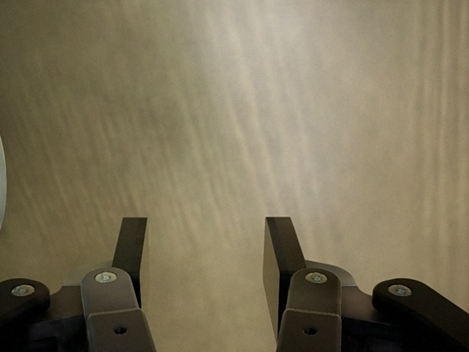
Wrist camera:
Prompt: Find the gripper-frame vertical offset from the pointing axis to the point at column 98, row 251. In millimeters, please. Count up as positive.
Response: -40

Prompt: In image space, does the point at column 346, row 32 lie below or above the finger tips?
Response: above

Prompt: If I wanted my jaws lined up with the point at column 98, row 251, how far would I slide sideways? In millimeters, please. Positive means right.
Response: -45

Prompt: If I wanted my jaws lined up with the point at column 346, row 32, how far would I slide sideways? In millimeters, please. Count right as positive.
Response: +57

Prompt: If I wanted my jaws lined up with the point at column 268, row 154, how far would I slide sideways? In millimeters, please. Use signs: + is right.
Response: +28

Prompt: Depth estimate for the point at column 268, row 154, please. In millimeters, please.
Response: 285

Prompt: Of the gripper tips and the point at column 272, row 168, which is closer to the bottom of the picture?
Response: the gripper tips

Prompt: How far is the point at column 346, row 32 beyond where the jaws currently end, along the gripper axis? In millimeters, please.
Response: 81

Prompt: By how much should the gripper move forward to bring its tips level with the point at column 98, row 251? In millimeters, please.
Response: 79

